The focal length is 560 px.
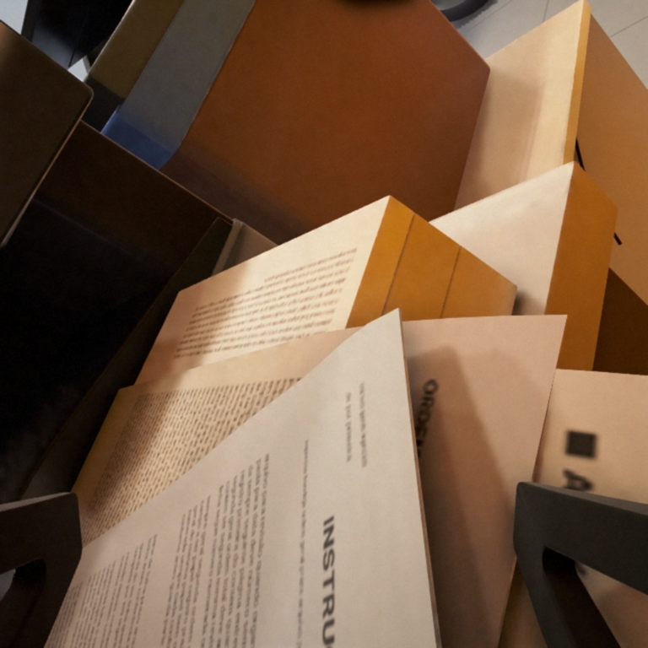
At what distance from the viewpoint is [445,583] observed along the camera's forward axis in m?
0.129

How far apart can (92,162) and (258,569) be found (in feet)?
1.075

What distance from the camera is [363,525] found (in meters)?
0.123

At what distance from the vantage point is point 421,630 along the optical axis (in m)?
0.101

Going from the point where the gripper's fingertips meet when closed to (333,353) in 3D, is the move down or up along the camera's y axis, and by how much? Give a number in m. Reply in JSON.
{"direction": "up", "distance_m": 0.031}

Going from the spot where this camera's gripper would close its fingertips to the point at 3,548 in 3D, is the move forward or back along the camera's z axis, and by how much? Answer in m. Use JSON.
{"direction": "back", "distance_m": 0.026}

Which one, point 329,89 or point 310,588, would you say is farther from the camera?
point 329,89

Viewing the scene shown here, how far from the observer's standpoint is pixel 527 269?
0.258 m

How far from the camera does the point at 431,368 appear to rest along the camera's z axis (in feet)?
0.523

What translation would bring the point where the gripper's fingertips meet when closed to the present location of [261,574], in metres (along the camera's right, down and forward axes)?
(-0.011, 0.027, 0.034)

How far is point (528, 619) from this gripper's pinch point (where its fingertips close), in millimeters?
55

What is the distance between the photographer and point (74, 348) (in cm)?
55.5

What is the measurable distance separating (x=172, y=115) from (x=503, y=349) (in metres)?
0.419

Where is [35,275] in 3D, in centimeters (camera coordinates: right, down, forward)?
(-26.5, -4.5, 51.7)

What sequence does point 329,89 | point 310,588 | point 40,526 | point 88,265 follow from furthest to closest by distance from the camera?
point 329,89 → point 88,265 → point 310,588 → point 40,526

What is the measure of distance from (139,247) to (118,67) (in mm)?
163

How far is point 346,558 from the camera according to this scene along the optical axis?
0.122m

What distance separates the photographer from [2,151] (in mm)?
307

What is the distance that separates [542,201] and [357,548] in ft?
0.687

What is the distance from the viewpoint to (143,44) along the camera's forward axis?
0.466 meters

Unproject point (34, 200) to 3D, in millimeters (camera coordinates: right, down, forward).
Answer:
(-191, -81, 371)

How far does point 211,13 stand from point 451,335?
482mm

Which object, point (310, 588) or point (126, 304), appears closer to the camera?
point (310, 588)

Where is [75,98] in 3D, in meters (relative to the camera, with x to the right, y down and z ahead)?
(-0.148, -0.135, 0.336)

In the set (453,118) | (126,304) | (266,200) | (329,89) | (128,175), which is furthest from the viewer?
(453,118)

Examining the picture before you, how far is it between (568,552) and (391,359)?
0.216 feet
